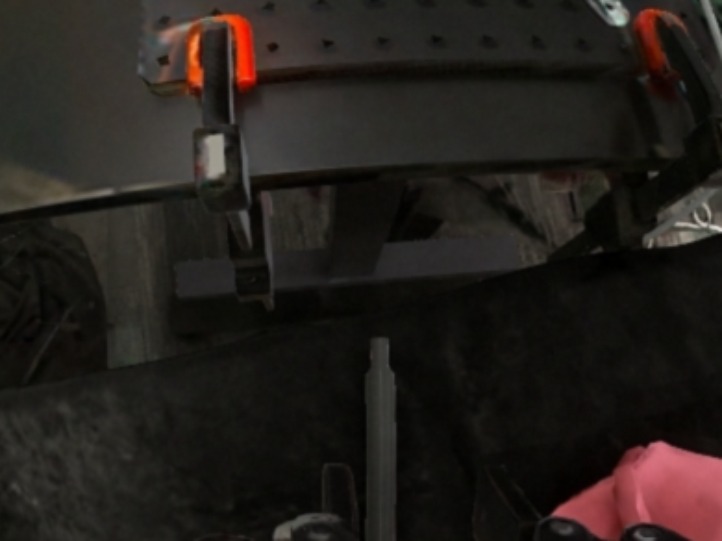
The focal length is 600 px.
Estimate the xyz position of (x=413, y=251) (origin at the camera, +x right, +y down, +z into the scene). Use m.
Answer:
(0.098, -0.036, 1.106)

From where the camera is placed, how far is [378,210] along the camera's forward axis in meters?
0.754

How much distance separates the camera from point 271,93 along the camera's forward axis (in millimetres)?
269

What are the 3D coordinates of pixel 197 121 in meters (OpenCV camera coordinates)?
(-0.074, -0.070, 0.263)

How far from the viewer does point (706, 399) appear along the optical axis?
223mm

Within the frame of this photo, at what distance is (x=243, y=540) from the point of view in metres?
0.109

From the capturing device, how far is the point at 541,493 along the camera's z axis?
205 mm

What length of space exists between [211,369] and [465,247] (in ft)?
3.100

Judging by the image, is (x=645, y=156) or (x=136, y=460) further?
(x=645, y=156)

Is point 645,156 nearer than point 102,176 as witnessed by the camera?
No

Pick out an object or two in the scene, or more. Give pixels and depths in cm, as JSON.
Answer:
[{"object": "pen", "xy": [378, 484], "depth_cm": 19.4}]

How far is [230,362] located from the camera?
0.687 ft

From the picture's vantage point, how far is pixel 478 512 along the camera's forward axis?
0.508 ft

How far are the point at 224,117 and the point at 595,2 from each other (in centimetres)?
20.7

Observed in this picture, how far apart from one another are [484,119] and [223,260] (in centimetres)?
86.3

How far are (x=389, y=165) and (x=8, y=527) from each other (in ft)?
0.731

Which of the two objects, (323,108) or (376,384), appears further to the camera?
(323,108)

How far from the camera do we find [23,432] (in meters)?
0.197
